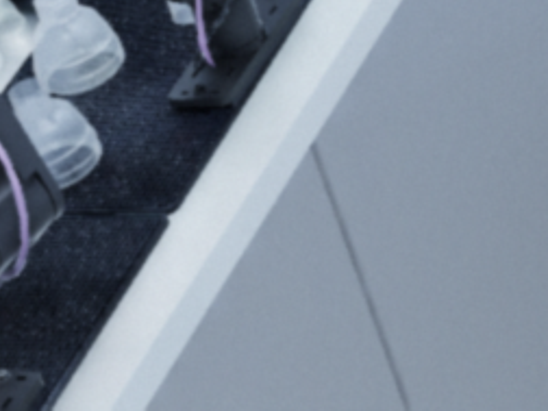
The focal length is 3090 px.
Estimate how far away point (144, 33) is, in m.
3.224
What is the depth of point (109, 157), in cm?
303.4
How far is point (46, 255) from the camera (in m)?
2.924
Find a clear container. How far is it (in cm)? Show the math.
Pixel: (59, 57)
Edge pixels: (39, 19), (101, 82)
Apparent span = √((101 - 39)² + (82 - 19)²) = 88 px
Real span ≈ 9.1 cm
Distance from the camera = focal length · real span / apparent span = 3090 · 9.1 / 88 = 319.5 cm
